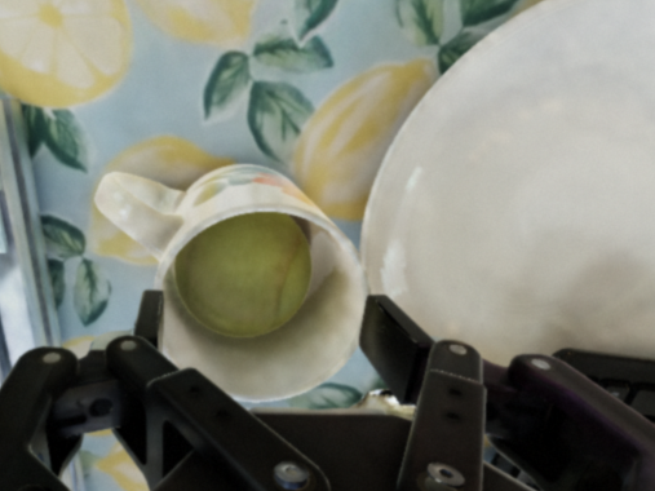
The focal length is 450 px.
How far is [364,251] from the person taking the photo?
9.66 inches

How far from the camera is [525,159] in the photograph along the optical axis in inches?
10.99

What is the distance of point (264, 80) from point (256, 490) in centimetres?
21.0

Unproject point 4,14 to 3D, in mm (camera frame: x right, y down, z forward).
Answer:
(-156, -112, 193)

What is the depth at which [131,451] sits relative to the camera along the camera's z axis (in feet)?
0.326

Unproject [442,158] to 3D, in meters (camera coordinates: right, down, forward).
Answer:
(0.049, -0.042, 0.263)

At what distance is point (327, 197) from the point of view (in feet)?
0.871

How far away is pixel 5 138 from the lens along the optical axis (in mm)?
183

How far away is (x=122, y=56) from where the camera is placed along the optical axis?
0.702ft

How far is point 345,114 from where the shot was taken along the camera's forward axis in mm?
254

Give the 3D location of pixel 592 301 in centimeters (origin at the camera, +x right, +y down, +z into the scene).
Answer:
(14.0, 3.6, 31.7)

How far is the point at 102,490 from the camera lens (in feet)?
0.944

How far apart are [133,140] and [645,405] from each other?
1.031 ft

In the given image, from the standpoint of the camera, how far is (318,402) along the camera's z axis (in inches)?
12.14
